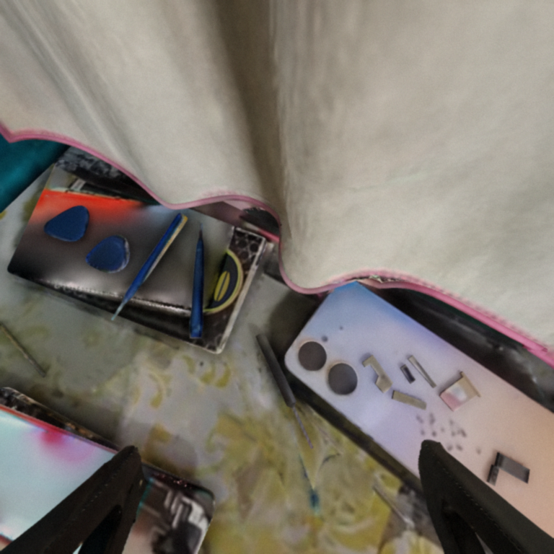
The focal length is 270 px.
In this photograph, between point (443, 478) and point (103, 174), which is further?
point (103, 174)

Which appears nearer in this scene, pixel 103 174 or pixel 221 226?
pixel 221 226

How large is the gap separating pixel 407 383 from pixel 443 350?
0.102 feet

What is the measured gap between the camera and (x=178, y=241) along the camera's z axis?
0.204 metres

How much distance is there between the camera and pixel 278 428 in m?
0.164

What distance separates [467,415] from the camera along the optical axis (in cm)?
15.1

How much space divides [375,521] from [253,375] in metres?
0.103

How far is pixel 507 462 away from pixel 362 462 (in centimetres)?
7.4

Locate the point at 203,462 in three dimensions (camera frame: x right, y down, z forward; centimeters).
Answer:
(-4.4, 11.1, 15.9)

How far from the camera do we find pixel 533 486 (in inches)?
5.48

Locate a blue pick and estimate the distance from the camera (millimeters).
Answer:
[103, 256], 199 millimeters

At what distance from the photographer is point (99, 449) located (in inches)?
5.84

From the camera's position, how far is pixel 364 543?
0.144 m

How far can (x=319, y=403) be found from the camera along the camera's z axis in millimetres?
168

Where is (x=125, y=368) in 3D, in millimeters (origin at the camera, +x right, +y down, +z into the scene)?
(-101, 61, 178)

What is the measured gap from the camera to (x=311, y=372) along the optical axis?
16.1 centimetres

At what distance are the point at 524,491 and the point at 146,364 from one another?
8.88 inches

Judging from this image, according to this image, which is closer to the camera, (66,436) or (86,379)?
(66,436)
